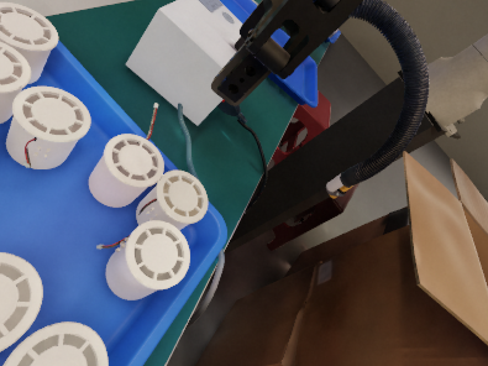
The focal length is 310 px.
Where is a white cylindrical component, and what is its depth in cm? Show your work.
Position in the image: (127, 161)
Edge pixels: (114, 137), (153, 184)
Size in pixels = sqrt((153 - 114)^2 + (184 - 137)^2) = 61 px
Real size ≈ 5.6 cm
Depth = focal length * real size / size in pixels = 310 * 5.6 / 61 = 28.5 cm
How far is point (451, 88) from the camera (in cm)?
66.9
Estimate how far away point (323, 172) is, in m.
0.859
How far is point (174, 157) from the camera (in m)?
0.402
